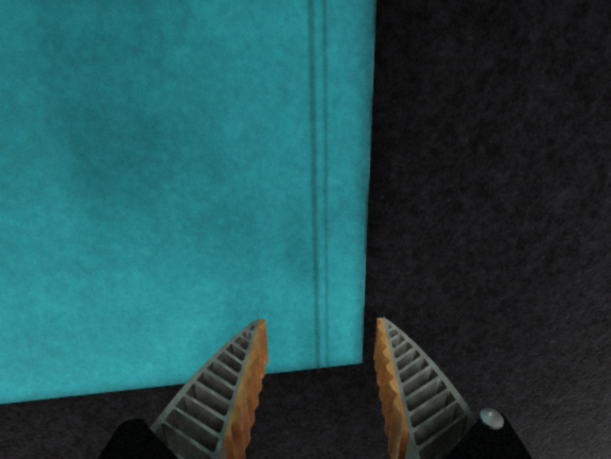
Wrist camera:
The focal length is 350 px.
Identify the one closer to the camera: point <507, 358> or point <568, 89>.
point <568, 89>

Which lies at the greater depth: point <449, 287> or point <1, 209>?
point <449, 287>

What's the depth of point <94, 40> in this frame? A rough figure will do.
0.10 meters

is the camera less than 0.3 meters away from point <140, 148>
yes

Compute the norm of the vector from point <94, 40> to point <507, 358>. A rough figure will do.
0.19 meters

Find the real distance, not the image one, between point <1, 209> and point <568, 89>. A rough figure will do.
0.18 meters

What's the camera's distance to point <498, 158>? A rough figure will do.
0.12 meters

